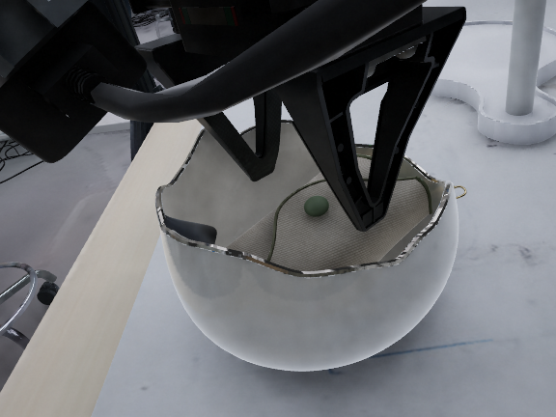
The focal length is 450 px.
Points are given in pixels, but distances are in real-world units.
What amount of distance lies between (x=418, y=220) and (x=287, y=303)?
0.321ft

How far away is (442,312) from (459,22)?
0.457ft

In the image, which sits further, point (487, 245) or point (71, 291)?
point (71, 291)

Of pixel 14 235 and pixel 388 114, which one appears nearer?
pixel 388 114

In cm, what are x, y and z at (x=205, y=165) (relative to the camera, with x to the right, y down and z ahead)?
(-3.8, -2.3, 24.3)

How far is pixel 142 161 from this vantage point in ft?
1.539

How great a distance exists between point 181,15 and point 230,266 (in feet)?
0.273

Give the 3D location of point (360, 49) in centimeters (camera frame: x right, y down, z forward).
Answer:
(2.2, -4.3, 12.0)

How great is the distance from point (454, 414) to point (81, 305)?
24.3 centimetres

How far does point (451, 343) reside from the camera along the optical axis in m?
0.207

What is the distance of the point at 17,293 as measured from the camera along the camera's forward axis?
53.38 inches

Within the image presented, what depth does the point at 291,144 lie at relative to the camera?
0.871 ft

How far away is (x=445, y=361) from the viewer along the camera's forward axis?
20.0 centimetres

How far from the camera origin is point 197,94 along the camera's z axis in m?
0.063

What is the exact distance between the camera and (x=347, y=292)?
15.1cm

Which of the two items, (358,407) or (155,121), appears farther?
(358,407)

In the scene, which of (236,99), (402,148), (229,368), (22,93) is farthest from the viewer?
(229,368)

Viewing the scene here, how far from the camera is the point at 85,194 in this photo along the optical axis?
5.767ft

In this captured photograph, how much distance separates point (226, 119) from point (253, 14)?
8.9 centimetres

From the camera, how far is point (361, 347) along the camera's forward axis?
167 mm

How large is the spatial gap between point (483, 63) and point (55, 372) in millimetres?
427

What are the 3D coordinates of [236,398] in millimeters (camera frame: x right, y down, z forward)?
(-19, 87, 209)

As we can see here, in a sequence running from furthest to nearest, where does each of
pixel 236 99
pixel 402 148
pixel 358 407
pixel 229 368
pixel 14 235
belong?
pixel 14 235, pixel 229 368, pixel 358 407, pixel 402 148, pixel 236 99
